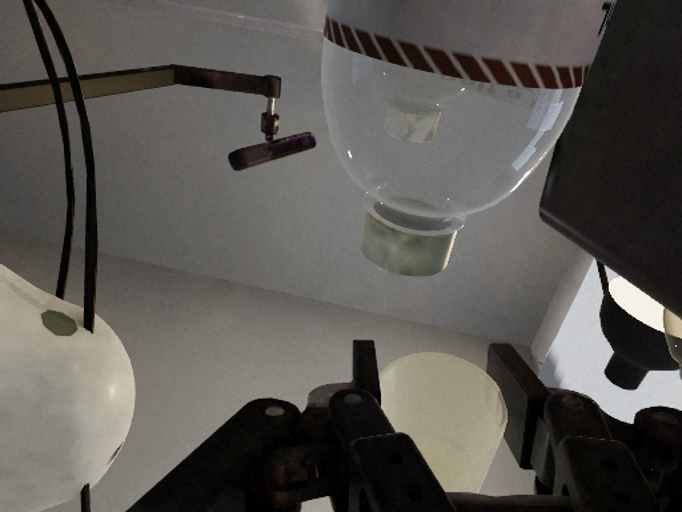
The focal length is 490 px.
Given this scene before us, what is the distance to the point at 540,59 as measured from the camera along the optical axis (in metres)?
0.095

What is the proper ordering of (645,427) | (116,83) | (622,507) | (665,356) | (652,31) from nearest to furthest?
(622,507), (645,427), (652,31), (116,83), (665,356)

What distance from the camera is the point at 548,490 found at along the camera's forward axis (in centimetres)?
12.2

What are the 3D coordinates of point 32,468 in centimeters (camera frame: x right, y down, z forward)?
(-13.3, 9.1, 21.3)

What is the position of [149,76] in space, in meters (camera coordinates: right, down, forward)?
(-0.267, -0.250, 0.690)

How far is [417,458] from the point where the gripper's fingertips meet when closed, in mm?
78

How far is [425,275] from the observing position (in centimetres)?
14.1

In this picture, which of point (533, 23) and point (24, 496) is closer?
point (533, 23)

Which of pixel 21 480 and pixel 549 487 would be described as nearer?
pixel 549 487

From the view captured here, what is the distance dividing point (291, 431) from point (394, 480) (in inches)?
1.26

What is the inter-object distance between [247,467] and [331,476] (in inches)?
1.03

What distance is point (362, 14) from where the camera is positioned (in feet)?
0.326

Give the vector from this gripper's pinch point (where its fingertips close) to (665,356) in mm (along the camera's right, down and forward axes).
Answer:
(514, 131, 662)

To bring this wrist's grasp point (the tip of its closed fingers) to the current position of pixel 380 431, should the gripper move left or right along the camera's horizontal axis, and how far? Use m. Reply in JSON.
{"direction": "left", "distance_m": 0.021}

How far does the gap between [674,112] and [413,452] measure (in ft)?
0.436

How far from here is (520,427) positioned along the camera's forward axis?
0.132 meters

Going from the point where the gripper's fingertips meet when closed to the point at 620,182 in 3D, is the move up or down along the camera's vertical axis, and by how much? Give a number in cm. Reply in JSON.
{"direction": "up", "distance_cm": 6.3}

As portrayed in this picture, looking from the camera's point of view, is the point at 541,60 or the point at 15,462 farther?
the point at 15,462

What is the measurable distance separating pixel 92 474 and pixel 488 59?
24.8 cm

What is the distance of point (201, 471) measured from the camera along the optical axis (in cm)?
9.1

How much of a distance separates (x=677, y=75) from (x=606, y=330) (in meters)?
0.860

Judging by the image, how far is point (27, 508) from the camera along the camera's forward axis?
22.4 centimetres

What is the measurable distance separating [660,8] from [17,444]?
286 mm

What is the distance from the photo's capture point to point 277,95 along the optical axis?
2.478 feet

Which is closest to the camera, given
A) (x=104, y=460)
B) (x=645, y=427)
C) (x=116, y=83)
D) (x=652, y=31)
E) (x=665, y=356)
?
(x=645, y=427)

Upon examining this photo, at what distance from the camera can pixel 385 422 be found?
108 mm

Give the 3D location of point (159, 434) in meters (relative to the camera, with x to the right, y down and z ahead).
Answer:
(-0.699, 0.684, 1.902)
